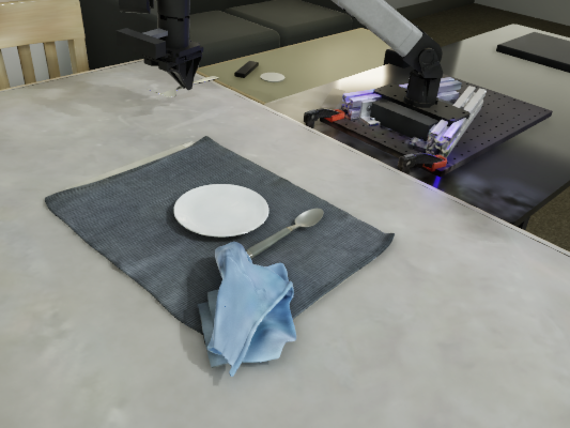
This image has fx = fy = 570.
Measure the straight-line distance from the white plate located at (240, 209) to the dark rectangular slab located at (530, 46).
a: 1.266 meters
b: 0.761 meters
a
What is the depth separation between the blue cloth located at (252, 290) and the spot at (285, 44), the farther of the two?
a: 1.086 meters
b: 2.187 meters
b
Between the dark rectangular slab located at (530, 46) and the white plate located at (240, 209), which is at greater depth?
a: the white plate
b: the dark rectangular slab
b
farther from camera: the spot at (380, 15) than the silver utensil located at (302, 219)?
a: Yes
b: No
a
